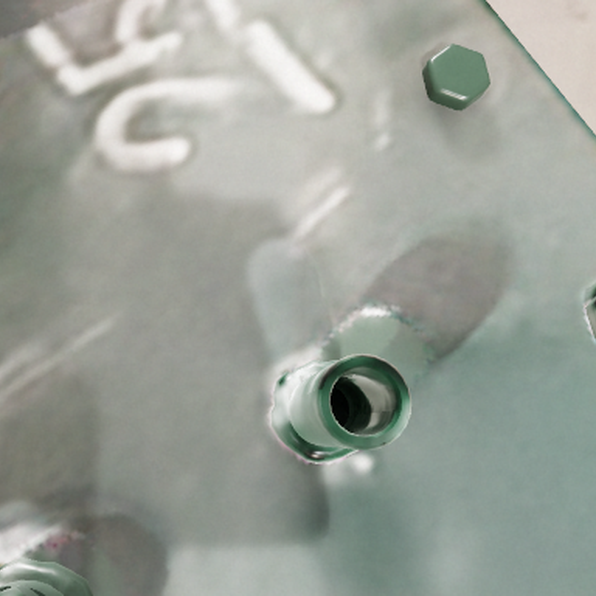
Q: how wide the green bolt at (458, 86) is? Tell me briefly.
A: Around 0.7 in across.
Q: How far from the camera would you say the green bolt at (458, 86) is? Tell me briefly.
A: The green bolt at (458, 86) sits about 7.8 in away.
